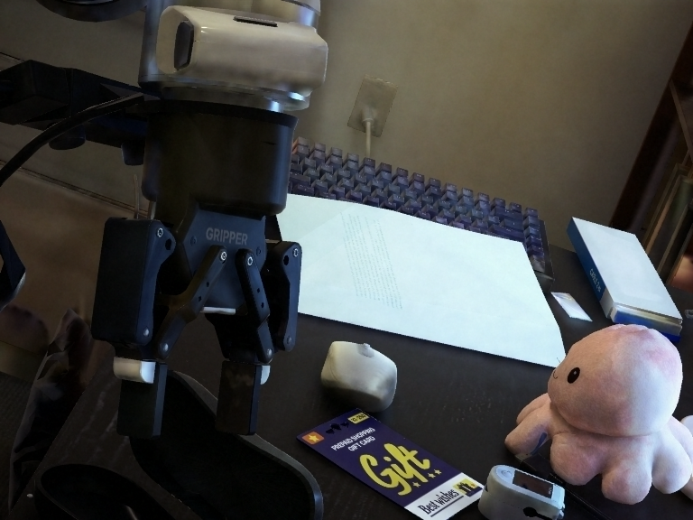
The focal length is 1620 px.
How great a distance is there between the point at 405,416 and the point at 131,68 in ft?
4.040

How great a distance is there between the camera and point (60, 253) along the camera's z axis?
2.573m

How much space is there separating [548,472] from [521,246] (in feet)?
1.445

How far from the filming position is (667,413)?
4.307ft

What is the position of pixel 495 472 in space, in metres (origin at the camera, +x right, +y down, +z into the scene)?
(0.114, 0.163, 1.241)

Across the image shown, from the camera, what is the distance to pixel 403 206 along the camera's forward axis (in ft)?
5.618

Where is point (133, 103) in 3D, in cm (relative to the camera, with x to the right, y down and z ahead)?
(-10.0, -7.3, 76.1)

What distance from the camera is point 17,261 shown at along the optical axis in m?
0.903

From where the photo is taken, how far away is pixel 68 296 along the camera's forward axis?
8.522 ft

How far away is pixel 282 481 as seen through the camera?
1.046 m

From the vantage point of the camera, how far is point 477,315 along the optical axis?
1.560 metres

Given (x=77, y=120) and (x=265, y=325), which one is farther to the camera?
(x=265, y=325)

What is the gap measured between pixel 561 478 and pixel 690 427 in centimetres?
23.3

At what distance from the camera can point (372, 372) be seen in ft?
4.393

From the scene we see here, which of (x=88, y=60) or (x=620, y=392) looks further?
(x=88, y=60)

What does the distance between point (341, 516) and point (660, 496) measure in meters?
0.333

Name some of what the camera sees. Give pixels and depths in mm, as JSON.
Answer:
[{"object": "white paper sheet", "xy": [411, 290], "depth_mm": 1557}, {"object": "paper slip", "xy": [574, 309], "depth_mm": 1700}, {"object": "gift card", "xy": [369, 439], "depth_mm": 1293}, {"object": "white computer mouse", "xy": [359, 375], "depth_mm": 1333}]

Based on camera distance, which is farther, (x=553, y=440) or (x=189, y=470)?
(x=553, y=440)
